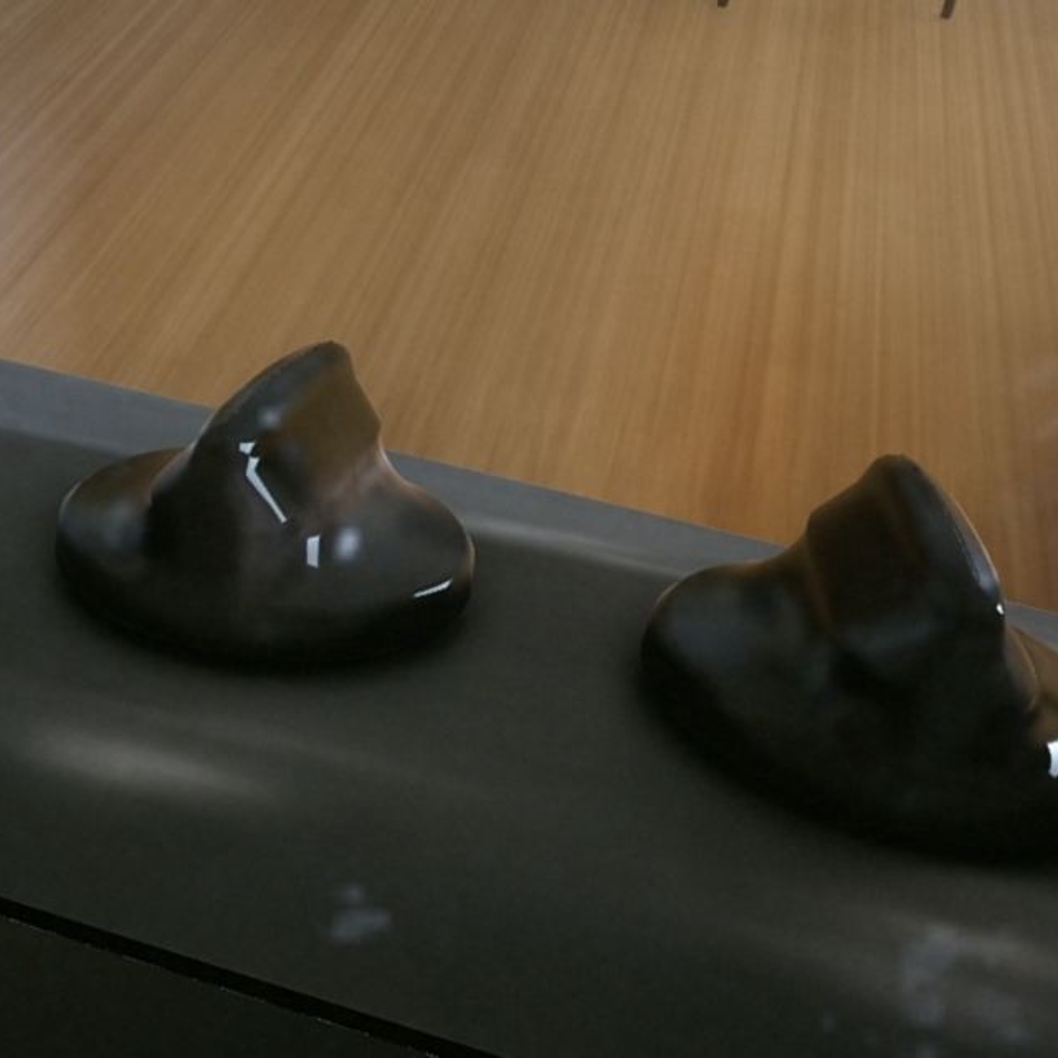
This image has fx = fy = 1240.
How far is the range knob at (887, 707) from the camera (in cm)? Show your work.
Actual size ≈ 2.7 cm
Edge pixels: (783, 790), (1006, 613)
Size in pixels = √((1006 - 783)² + (790 - 613)²) = 285 px
Depth = focal length × actual size / size in pixels = 1240 × 2.7 / 285 = 11.7 cm
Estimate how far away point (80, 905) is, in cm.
10.8
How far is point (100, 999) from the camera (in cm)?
10.1
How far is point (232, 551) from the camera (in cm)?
13.4
